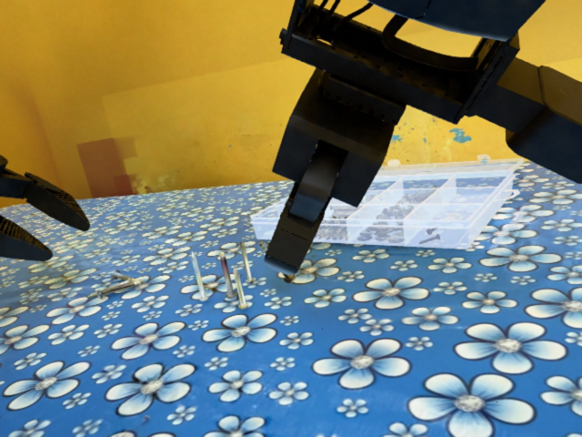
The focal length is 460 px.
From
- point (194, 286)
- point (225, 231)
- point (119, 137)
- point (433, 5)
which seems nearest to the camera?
point (433, 5)

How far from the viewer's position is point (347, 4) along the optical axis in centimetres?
96.0

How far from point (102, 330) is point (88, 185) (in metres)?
0.926

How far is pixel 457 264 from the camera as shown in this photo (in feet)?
1.367

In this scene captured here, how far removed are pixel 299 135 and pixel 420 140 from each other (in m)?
0.836

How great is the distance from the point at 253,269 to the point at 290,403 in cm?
23.0

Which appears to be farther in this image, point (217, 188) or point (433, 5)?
point (217, 188)

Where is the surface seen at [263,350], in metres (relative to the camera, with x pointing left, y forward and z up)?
(0.021, 0.337, -0.097)

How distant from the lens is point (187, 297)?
45.3 cm

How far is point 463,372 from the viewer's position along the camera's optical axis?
10.81 inches

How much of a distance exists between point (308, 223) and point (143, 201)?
0.747 m

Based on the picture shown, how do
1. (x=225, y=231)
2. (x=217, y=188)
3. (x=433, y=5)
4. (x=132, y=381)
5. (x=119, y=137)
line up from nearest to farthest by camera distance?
(x=433, y=5)
(x=132, y=381)
(x=225, y=231)
(x=217, y=188)
(x=119, y=137)

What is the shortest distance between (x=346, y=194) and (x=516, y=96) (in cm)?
9.6

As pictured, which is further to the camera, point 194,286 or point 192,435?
point 194,286

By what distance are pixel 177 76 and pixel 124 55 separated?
0.144 meters

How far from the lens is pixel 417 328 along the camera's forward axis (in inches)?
12.95

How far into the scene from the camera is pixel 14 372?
0.370m

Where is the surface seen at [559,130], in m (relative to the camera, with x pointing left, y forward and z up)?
(-0.126, 0.213, 0.041)

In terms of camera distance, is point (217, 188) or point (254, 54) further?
point (254, 54)

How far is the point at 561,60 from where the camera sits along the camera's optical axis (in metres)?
0.907

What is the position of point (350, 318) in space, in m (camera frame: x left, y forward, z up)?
(-0.047, 0.359, -0.078)

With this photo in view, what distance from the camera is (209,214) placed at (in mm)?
764

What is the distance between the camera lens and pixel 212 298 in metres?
0.441
